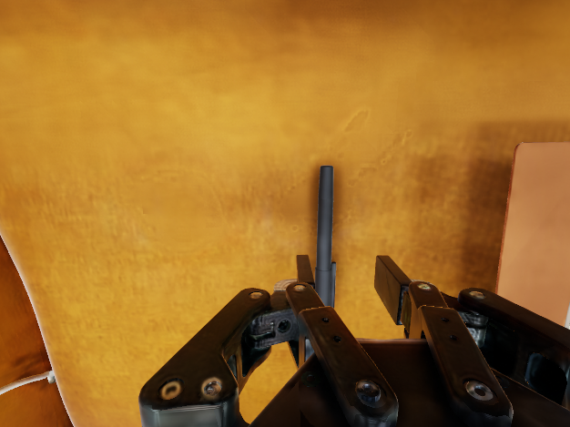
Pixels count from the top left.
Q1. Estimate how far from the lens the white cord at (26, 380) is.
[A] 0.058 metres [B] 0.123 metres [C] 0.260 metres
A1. [C]

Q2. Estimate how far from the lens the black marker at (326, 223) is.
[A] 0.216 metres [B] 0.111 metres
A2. [A]

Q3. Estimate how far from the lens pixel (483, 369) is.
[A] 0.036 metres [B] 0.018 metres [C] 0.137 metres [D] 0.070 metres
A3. [D]

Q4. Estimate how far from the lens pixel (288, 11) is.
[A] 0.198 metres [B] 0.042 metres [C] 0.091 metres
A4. [A]

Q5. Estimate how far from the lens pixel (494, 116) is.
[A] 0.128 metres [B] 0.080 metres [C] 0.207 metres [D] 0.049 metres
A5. [C]

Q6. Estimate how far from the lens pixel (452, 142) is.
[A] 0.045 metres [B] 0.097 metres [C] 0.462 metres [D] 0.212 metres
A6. [D]

